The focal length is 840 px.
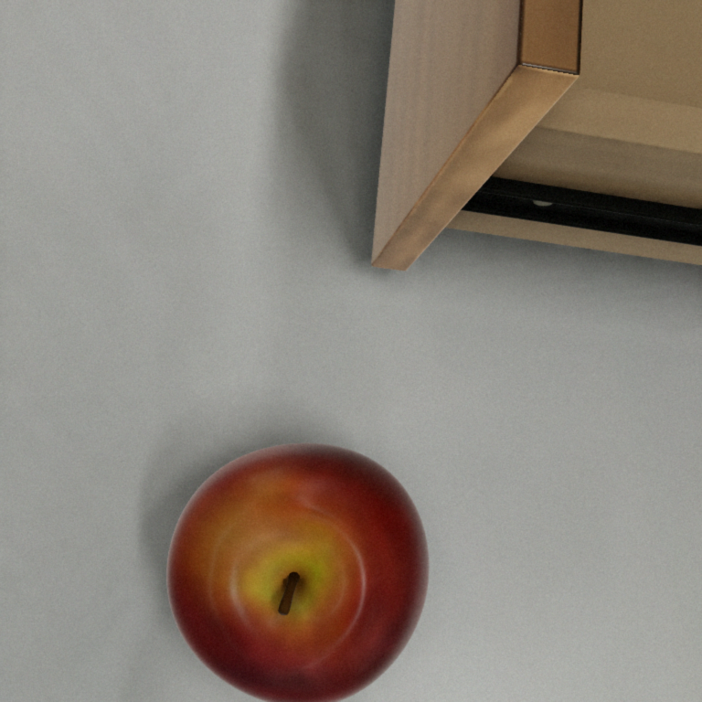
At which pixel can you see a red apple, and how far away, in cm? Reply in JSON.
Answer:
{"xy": [286, 594], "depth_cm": 24.0}

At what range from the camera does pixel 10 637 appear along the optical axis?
292mm

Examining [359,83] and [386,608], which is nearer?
[386,608]

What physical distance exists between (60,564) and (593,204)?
8.52 inches

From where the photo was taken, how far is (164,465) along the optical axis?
0.311m

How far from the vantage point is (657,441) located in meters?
0.343

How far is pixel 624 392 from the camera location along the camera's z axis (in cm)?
34.5

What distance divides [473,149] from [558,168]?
3.3 cm

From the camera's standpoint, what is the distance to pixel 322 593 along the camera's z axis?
0.243 meters

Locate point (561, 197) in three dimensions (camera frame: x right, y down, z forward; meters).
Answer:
(0.061, -0.044, 0.243)

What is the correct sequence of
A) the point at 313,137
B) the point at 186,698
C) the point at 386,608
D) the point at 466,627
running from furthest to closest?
the point at 313,137 > the point at 466,627 > the point at 186,698 > the point at 386,608

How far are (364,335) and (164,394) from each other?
8.0 cm

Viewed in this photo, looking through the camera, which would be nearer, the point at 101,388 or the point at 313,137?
the point at 101,388

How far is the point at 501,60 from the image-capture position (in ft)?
0.610

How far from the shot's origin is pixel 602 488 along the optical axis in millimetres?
336

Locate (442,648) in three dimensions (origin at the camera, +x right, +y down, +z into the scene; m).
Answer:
(0.034, 0.111, 0.314)

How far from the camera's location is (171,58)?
1.116ft

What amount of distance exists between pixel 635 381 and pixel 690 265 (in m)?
0.058
